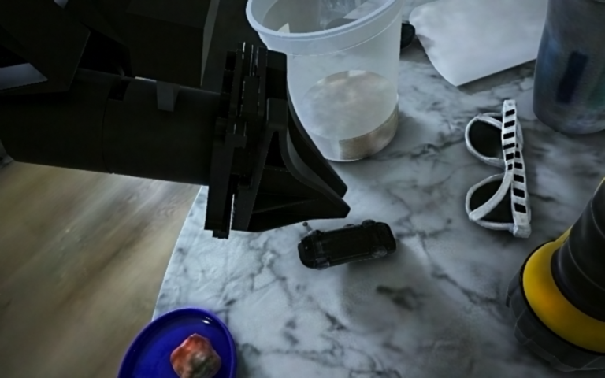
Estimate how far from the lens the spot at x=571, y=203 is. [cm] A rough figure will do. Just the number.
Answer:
27
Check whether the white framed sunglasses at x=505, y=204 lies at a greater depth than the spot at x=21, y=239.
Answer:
No.
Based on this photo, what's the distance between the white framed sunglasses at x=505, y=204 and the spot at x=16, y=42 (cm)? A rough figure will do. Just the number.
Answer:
30
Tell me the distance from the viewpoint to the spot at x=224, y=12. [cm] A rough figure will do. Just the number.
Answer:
71
